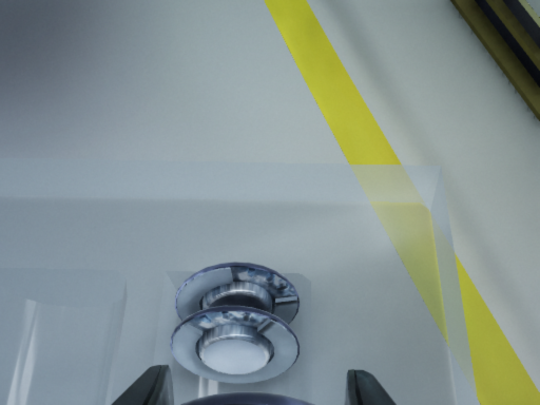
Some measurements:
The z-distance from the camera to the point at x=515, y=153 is 0.197 metres.
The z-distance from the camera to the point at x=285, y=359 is 0.144 metres.
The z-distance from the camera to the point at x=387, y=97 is 0.210 metres.
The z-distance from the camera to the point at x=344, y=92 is 0.211 metres.
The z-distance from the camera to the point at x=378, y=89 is 0.212 metres.
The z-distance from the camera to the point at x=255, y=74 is 0.216 metres.
